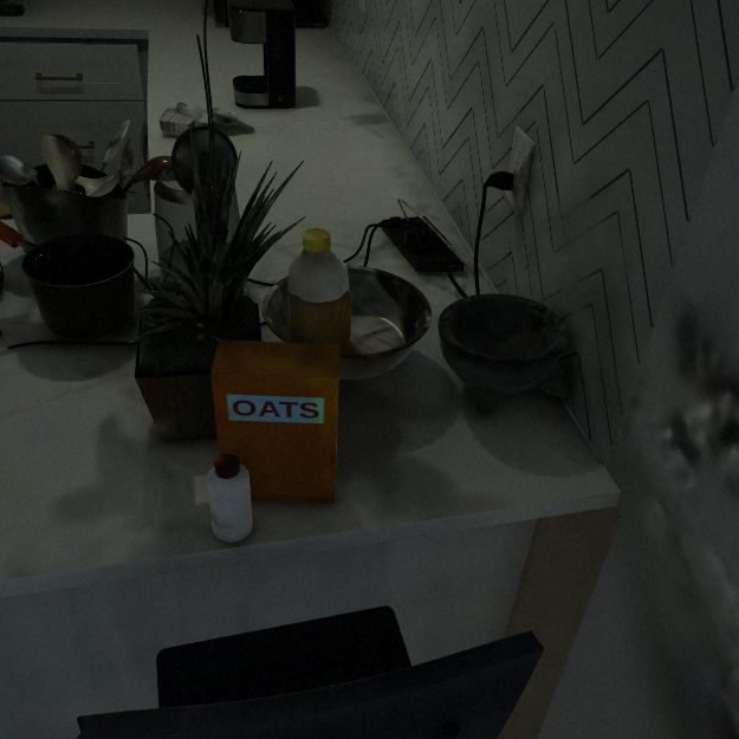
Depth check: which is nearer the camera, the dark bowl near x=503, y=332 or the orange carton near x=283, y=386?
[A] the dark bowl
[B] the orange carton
[B]
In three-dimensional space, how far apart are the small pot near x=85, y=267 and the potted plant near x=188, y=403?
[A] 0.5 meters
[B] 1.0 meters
[A]
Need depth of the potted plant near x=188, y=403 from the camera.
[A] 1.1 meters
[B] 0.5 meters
[A]
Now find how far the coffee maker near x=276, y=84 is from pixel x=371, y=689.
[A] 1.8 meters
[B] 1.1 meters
[A]
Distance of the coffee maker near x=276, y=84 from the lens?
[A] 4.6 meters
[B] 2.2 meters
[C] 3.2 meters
[B]
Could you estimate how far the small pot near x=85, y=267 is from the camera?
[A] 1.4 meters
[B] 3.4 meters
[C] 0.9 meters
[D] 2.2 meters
[A]
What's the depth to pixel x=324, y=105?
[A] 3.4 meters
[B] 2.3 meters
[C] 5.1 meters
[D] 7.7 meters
[B]
